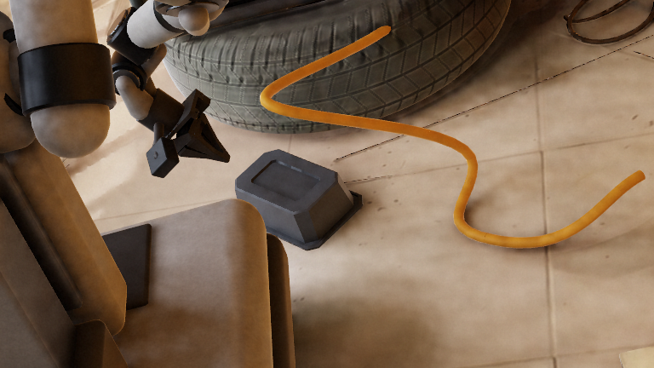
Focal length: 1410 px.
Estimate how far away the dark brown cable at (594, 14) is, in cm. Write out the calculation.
Actual span: about 8.8 cm
Edge pixels: (575, 22), (627, 2)
Apparent span = sqrt((627 - 575)^2 + (22 - 2)^2) = 56 px
Depth = focal length * actual span / apparent span = 1410 * 8.8 / 56 = 221.6 cm
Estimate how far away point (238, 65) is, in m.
2.139
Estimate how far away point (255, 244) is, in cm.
177.8
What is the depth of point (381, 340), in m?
1.847
